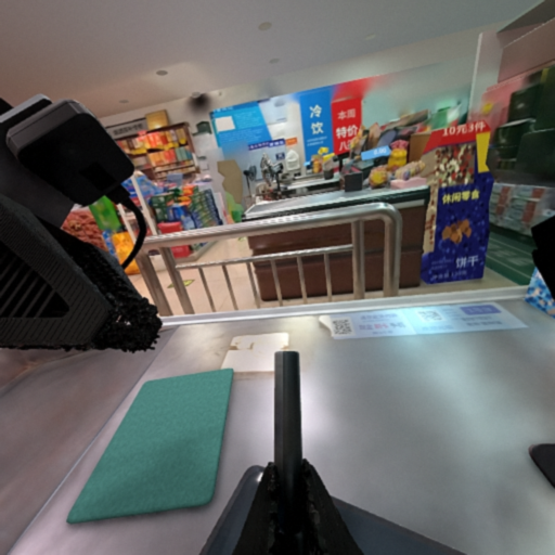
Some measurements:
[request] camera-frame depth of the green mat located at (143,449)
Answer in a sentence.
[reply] From the lens, the green mat located at (143,449) is about 0.303 meters away.
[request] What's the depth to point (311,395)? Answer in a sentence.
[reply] Point (311,395) sits 0.342 meters from the camera.
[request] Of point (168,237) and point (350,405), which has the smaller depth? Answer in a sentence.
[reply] For point (168,237) versus point (350,405), closer to the camera is point (350,405).
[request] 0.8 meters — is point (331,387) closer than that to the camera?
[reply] Yes.
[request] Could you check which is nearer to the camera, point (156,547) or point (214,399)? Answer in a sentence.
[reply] Checking point (156,547) against point (214,399), the one with less depth is point (156,547).
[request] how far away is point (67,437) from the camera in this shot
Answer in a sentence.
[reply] Point (67,437) sits 0.358 meters from the camera.
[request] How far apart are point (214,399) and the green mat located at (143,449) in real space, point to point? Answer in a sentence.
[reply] The estimated distance from the green mat located at (143,449) to point (214,399) is 0.100 meters.
